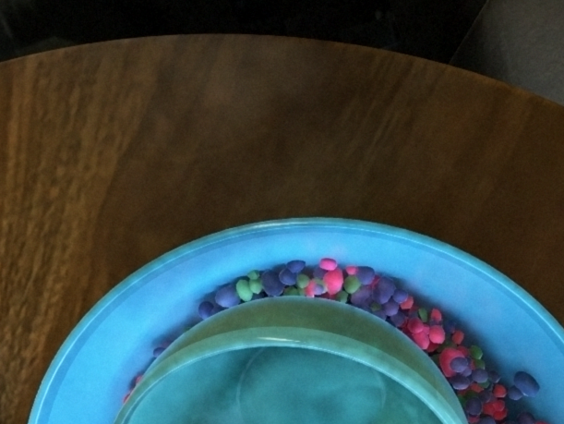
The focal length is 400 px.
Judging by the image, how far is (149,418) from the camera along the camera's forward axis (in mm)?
71

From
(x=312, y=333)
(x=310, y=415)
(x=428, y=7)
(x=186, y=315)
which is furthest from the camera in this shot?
(x=428, y=7)

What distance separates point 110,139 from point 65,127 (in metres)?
0.019

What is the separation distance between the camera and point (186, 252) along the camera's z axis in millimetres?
106

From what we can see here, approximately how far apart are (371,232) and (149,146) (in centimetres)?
12.1

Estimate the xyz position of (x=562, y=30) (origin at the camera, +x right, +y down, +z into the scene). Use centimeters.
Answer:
(52.2, -31.7, 74.5)

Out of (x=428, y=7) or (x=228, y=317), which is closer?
(x=228, y=317)

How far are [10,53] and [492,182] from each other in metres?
1.512

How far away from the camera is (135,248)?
7.41 inches

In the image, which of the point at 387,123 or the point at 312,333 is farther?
the point at 387,123

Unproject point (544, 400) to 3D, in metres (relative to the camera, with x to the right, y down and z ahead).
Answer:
(0.083, 0.059, 0.102)

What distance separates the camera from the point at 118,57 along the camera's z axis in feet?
0.629

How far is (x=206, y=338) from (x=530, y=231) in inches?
6.17

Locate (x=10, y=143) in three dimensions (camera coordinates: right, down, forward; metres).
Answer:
(-0.108, -0.021, 0.199)

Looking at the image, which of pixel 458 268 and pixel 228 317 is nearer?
pixel 228 317

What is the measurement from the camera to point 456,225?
0.164m

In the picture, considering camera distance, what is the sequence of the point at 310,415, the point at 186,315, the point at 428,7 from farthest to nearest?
the point at 428,7 → the point at 186,315 → the point at 310,415

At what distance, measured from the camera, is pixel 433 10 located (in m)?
1.198

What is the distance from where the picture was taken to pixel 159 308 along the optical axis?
12.3cm

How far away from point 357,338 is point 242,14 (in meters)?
0.957

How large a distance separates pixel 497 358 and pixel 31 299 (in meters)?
0.199

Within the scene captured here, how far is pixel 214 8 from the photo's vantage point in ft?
4.258

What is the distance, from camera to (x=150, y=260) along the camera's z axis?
0.187 meters
